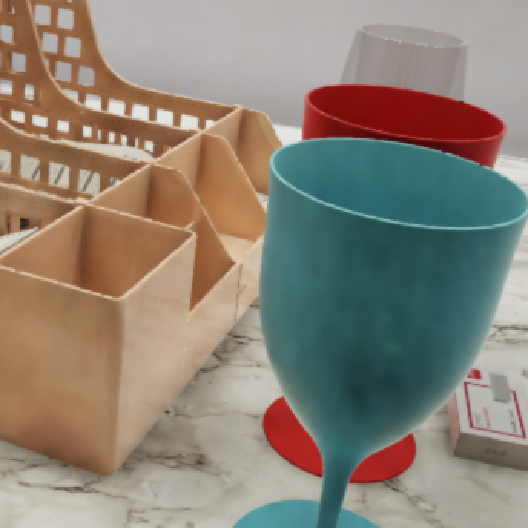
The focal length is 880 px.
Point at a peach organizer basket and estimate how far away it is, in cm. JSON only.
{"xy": [68, 344], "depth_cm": 37.2}
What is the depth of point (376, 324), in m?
0.263
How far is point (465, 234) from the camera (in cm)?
25.0
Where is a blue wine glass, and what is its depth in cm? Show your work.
Position in the image: (359, 267)
Endpoints: (262, 335), (477, 360)
Size in pixels = sqrt((477 - 262)^2 + (360 - 335)^2) = 216 px
Real size: about 6.9 cm
Distance from the camera = focal length * real size / size in pixels = 880 * 6.9 / 216 = 28.1 cm
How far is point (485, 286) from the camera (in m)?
0.266
